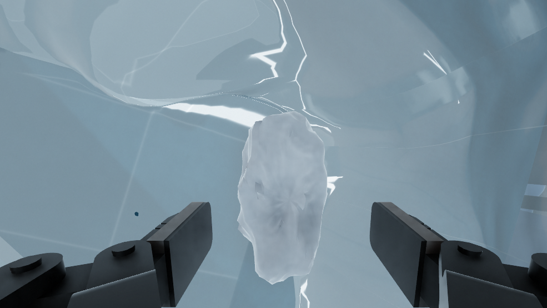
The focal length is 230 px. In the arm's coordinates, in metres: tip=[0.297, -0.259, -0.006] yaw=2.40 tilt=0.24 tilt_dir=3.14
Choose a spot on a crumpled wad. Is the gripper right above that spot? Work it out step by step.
Crumpled wad: pixel (275, 212)
Going straight down, the gripper lands at: (287, 217)
Error right in the image ≈ -0.006 m
Error up in the image ≈ 0.002 m
Image right, in the arm's axes = (cos(yaw), sin(yaw)) = (cos(2.40), sin(2.40)) = (-0.737, 0.675)
Image up, in the arm's axes = (-sin(yaw), cos(yaw)) = (-0.675, -0.737)
Move = error right × image right + error up × image up = -0.006 × (-0.737, 0.675) + 0.002 × (-0.675, -0.737) = (0.003, -0.006) m
New position = tip + move = (0.297, -0.259) + (0.003, -0.006) = (0.300, -0.265) m
Length of the move = √(0.003² + (-0.006)²) = 0.007 m
Lined up (within 0.02 m)? 0.007 < 0.02, so yes
